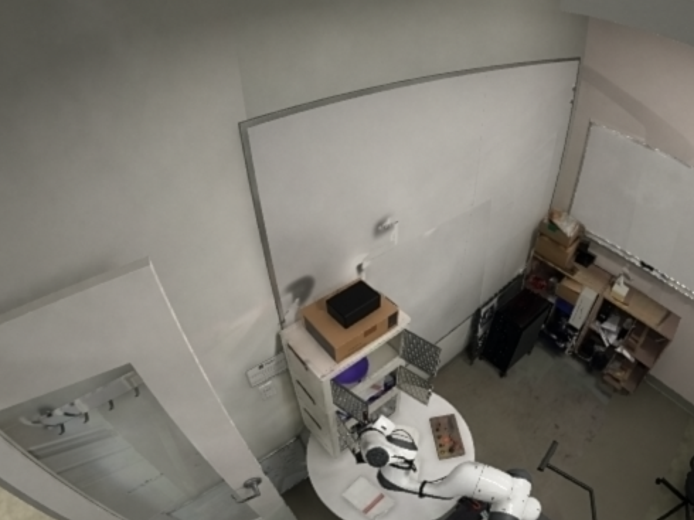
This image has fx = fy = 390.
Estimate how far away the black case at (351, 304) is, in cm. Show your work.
Actual size: about 19.3 cm
Edge pixels: (332, 317), (375, 290)
Apparent size = sqrt((375 - 332)^2 + (317 - 290)^2) = 51 px
Depth = focal length * actual size / apparent size = 390 * 19.3 / 51 = 147.6 cm
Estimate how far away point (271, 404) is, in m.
1.831
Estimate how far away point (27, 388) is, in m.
0.754
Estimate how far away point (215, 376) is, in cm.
149.7
